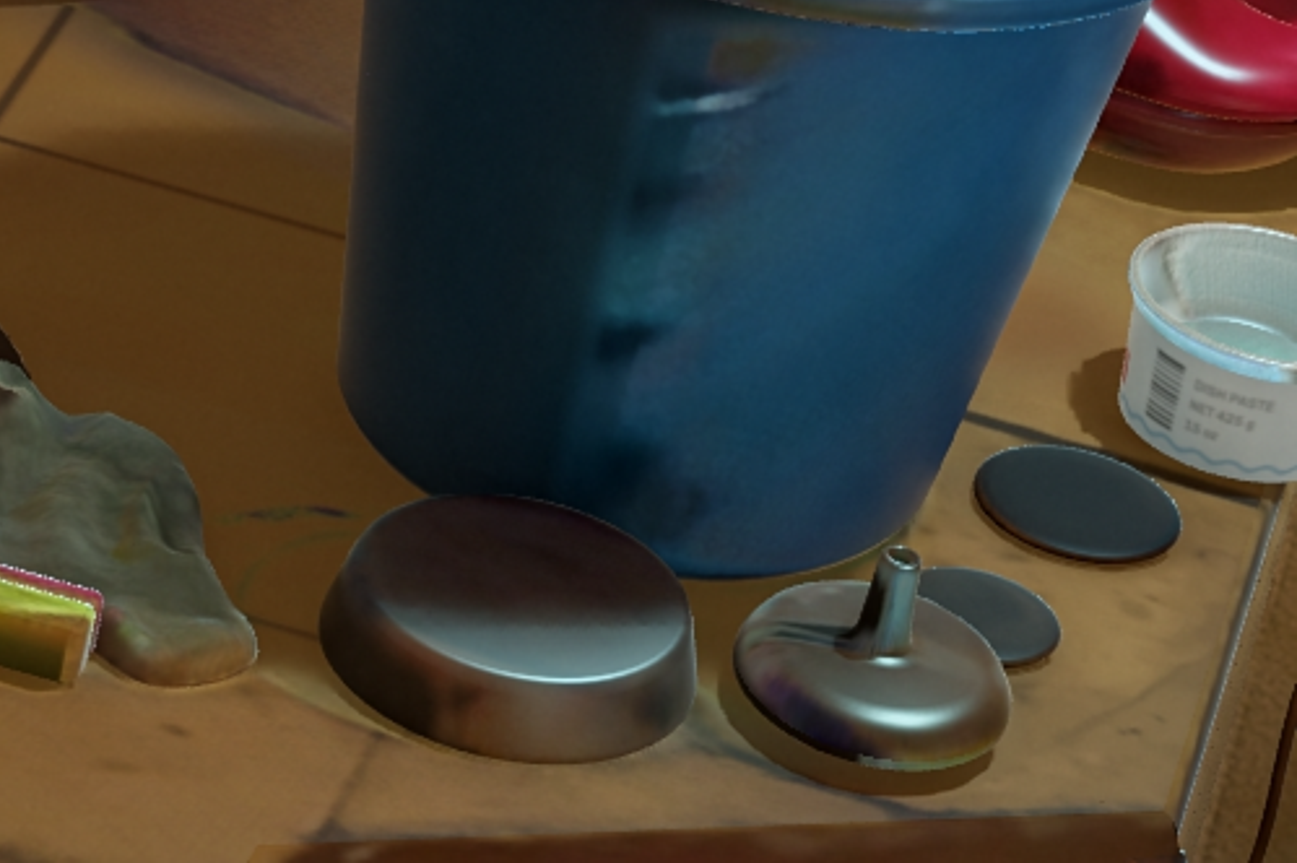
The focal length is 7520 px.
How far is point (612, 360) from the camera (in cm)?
255.0
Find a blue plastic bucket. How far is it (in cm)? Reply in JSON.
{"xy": [708, 240], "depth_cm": 251.5}
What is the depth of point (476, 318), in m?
2.569
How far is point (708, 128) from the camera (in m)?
2.489
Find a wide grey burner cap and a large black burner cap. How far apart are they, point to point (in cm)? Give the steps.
Wide grey burner cap: at (437, 643), depth: about 249.2 cm
Large black burner cap: at (1095, 526), depth: about 267.9 cm
Offset across the image: about 23.9 cm
Depth offset = 267.9 - 249.2 = 18.7 cm
Distance = sqrt(offset across the image^2 + depth offset^2) = sqrt(23.9^2 + 18.7^2) = 30.3 cm
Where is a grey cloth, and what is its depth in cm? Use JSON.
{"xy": [128, 539], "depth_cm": 254.2}
